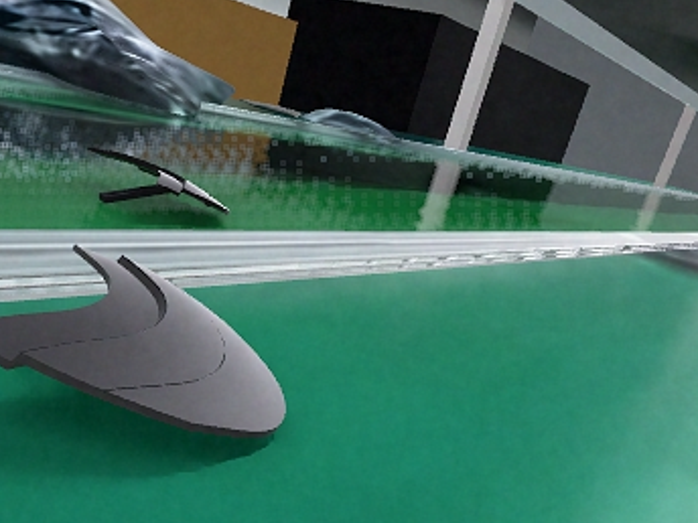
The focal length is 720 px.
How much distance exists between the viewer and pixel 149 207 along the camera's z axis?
35.7 cm

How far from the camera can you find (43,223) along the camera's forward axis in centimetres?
27.8

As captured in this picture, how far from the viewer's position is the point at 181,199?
0.399 meters

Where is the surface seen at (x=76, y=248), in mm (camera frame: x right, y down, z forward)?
(-72, -4, 182)

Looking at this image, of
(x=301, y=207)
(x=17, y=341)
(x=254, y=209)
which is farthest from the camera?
(x=301, y=207)

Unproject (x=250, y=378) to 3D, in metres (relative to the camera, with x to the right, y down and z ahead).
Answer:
(-0.022, 0.026, 0.159)

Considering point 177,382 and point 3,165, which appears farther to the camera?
point 3,165

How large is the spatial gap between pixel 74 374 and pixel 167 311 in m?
0.042

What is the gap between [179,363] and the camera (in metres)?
0.140

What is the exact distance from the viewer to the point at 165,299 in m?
0.165

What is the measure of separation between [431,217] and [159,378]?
0.478 metres

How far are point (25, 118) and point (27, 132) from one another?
0.239ft

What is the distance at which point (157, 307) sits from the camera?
164 millimetres

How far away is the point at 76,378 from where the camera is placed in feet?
0.382

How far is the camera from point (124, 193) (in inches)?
13.47

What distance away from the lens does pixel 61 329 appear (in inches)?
5.09

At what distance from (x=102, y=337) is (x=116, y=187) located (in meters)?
0.267

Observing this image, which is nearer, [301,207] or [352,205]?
[301,207]

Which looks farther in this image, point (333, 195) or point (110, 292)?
point (333, 195)

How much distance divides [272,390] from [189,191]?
182 millimetres

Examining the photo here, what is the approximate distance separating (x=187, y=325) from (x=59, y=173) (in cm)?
26.1

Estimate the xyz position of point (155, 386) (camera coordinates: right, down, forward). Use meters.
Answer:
(-0.036, 0.023, 0.128)

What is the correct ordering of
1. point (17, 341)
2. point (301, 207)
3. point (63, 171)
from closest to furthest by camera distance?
1. point (17, 341)
2. point (63, 171)
3. point (301, 207)
